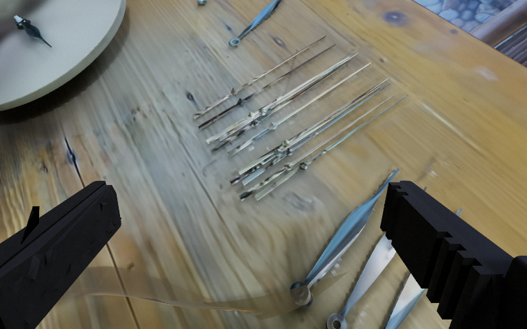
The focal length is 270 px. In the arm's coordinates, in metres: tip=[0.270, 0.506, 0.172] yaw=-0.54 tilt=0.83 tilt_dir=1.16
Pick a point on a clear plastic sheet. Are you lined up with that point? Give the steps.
Clear plastic sheet: at (135, 288)
Spot straight below the gripper: (280, 248)
Gap right in the image ≈ -0.087 m
Gap up in the image ≈ -0.023 m
Image right, in the arm's axes = (cos(yaw), sin(yaw)) = (cos(-0.54), sin(-0.54)) = (0.858, -0.514)
Image up, in the arm's axes = (-sin(yaw), cos(yaw)) = (0.514, 0.858)
Move = gap right × image right + gap up × image up = -0.087 × (0.858, -0.514) + (-0.023) × (0.514, 0.858) = (-0.086, 0.025) m
Goal = tip + move = (0.270, 0.506) + (-0.086, 0.025) = (0.184, 0.531) m
Length of the move = √((-0.086)² + 0.025²) = 0.090 m
Lined up (within 0.02 m)? 0.090 ≥ 0.02, so no
